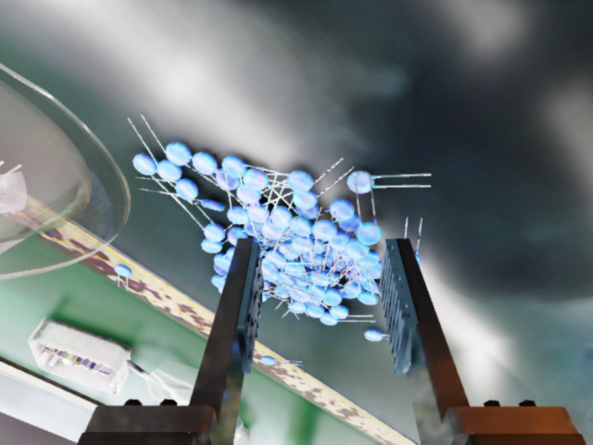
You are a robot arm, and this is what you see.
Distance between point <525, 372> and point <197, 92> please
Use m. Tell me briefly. I get 0.287 m.
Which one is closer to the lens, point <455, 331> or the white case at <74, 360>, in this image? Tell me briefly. Pretty sure it's point <455, 331>.
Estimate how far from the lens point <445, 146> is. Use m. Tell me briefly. The camera is 0.179 m from point <445, 146>.
